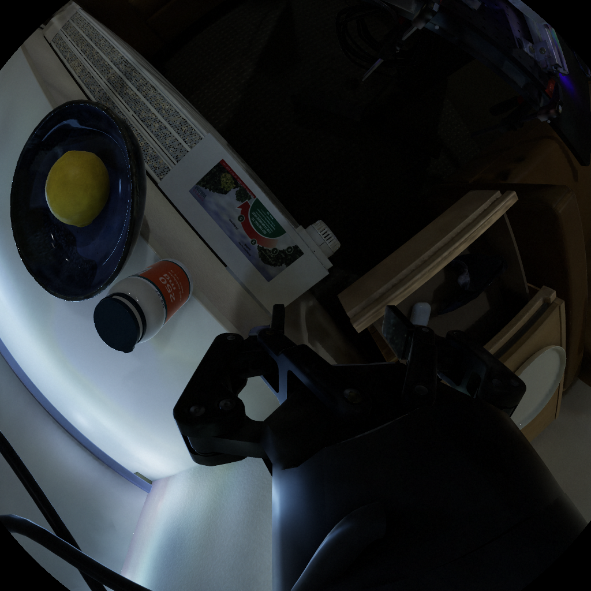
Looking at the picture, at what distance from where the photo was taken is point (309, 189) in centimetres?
92.4

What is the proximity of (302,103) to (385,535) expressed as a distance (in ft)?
3.374

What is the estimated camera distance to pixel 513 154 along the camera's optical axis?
1.770 feet

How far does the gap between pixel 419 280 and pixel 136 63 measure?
2.086 feet

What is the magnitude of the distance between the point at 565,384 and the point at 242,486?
1.000 metres

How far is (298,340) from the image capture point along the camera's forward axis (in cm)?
48.4

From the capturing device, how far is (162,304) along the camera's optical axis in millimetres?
172

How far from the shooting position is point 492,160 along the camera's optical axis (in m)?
0.647

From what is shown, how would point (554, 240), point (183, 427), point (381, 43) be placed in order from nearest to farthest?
point (183, 427) < point (381, 43) < point (554, 240)

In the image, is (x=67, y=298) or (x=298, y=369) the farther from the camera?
(x=67, y=298)

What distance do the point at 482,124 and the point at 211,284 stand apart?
4.543 feet

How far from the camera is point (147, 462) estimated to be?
36.2 cm

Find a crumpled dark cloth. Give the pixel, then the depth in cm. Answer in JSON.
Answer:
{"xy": [474, 282], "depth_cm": 41.9}

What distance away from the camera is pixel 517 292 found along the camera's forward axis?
1.421 ft

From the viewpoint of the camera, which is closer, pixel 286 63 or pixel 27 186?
pixel 27 186

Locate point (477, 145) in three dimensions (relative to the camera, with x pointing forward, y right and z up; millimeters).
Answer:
(845, 856, 709)

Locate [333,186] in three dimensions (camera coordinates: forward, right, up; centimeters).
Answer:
(92.3, 14.9, 42.1)

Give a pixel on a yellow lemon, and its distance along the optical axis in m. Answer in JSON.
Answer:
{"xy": [75, 177], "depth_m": 0.141}

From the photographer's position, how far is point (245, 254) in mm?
400
